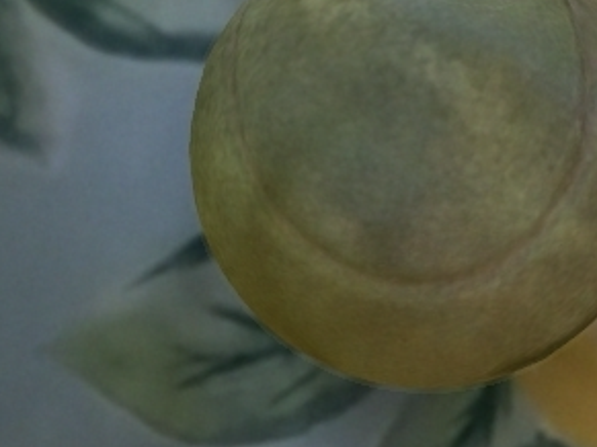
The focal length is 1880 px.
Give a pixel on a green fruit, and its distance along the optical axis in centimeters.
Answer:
(372, 99), 23.4 centimeters

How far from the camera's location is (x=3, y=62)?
30.2 cm

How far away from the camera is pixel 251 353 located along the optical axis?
30.9 centimetres

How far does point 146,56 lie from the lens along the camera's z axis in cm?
30.1

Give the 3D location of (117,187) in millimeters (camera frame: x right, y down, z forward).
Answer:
(-29, -6, 305)

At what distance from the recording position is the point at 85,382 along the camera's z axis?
1.025 ft

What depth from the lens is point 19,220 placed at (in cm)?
30.8

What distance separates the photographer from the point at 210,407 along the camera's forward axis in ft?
1.023

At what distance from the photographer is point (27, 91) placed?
0.995ft

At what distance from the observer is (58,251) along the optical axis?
0.308 metres
